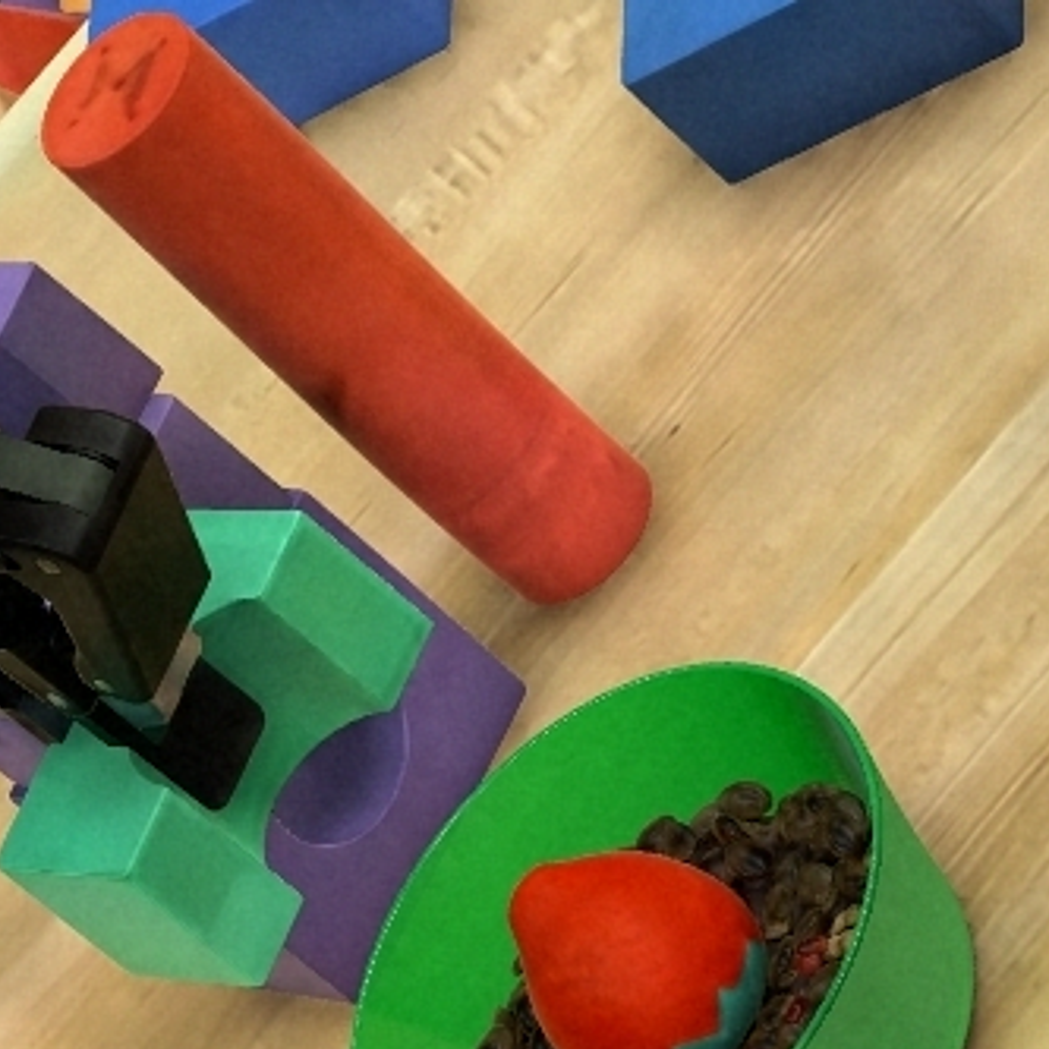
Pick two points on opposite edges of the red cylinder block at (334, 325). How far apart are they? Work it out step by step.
True size ≈ 3.7 cm
Opposite edges: (283, 380), (412, 243)
Size in the image = sqrt((412 - 283)^2 + (380 - 243)^2) = 188 px
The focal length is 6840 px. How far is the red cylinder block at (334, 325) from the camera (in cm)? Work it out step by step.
Depth = focal length * true size / size in the image = 6840 * 3.7 / 188 = 134.6 cm
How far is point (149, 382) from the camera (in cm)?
131.6
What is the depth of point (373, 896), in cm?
135.8
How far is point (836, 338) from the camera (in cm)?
138.0
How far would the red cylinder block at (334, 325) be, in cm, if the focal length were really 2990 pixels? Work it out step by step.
Depth = focal length * true size / size in the image = 2990 * 3.7 / 188 = 58.8 cm
